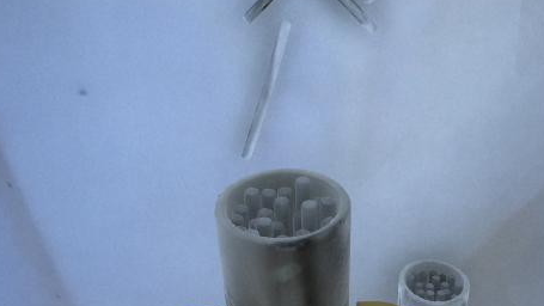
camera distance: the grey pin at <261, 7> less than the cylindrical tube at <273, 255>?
no

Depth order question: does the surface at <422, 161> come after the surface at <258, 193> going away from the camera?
yes

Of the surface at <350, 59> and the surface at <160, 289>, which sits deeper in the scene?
the surface at <160, 289>

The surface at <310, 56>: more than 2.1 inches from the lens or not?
yes

